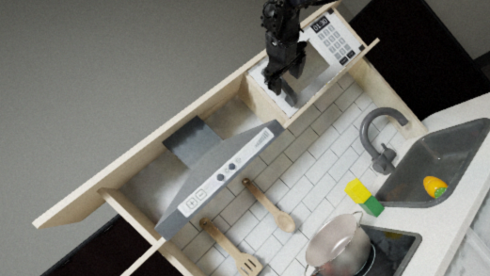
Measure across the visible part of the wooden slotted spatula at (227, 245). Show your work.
True span: about 15.7 cm
Edge pixels: (201, 219), (256, 274)
Span in the image = sqrt((256 - 201)^2 + (274 - 219)^2) = 78 px
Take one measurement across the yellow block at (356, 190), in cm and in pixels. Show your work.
True span: about 5.0 cm
Edge pixels: (349, 182), (365, 200)
Span in the image = sqrt((365 - 349)^2 + (200 - 182)^2) = 24 px
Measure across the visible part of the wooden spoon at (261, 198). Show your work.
True span: about 15.4 cm
Edge pixels: (242, 179), (293, 230)
Span in the image = sqrt((293 - 242)^2 + (230 - 179)^2) = 72 px
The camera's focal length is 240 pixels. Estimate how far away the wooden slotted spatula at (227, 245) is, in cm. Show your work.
Depth = focal length * true span / span in the image = 240 * 15.7 / 78 = 48.3 cm
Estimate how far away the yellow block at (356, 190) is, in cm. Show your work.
Depth = focal length * true span / span in the image = 240 * 5.0 / 24 = 50.0 cm
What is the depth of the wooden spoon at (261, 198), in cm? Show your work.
Depth = focal length * true span / span in the image = 240 * 15.4 / 72 = 51.3 cm
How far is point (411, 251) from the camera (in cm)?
34.8
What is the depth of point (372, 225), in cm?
47.3
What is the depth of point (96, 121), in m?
1.527
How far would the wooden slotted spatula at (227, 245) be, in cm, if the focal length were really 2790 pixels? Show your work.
Depth = focal length * true span / span in the image = 2790 * 15.7 / 78 = 561.6 cm
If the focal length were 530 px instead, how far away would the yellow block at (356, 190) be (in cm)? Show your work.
Depth = focal length * true span / span in the image = 530 * 5.0 / 24 = 110.4 cm
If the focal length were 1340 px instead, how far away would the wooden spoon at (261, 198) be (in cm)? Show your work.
Depth = focal length * true span / span in the image = 1340 * 15.4 / 72 = 286.6 cm
